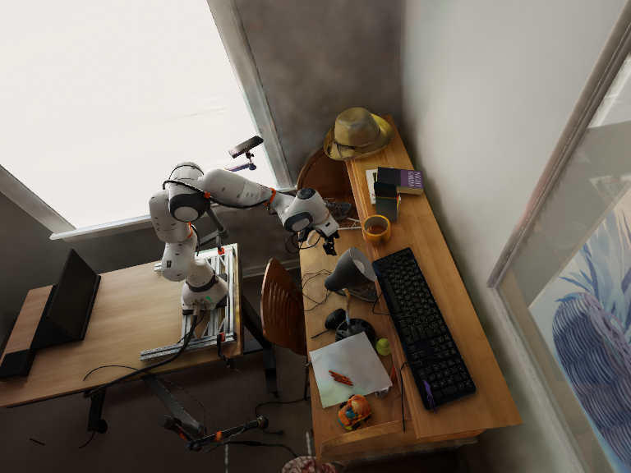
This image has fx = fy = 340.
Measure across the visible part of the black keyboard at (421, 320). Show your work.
Real size ≈ 43.6 cm
Opposite edges: (396, 252), (452, 402)
Size in the image = √((452 − 396)² + (402 − 252)²) = 160 px
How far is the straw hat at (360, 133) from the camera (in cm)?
138.6
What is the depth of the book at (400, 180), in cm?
123.0
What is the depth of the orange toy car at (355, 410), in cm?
117.5
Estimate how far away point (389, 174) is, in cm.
126.1
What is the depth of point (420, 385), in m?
0.84
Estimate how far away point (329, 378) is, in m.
1.30
